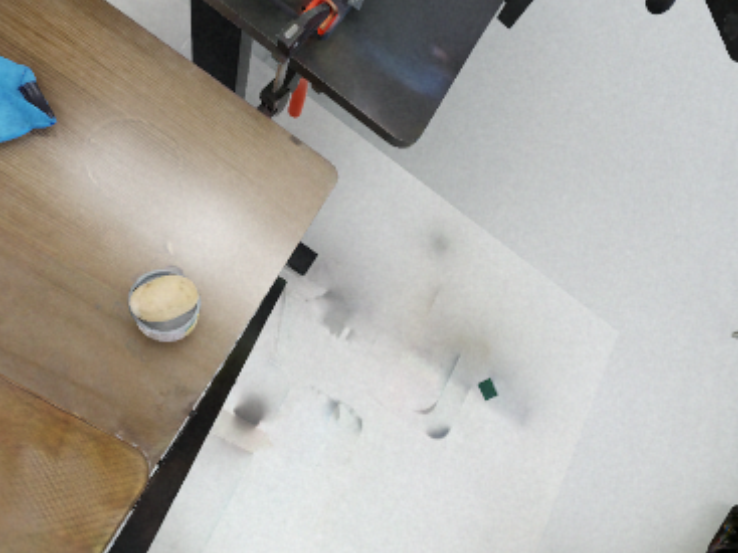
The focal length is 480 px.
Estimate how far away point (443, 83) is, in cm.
61.2
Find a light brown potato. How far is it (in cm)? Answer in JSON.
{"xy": [179, 288], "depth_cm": 45.8}
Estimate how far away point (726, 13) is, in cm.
36.5
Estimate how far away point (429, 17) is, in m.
0.622
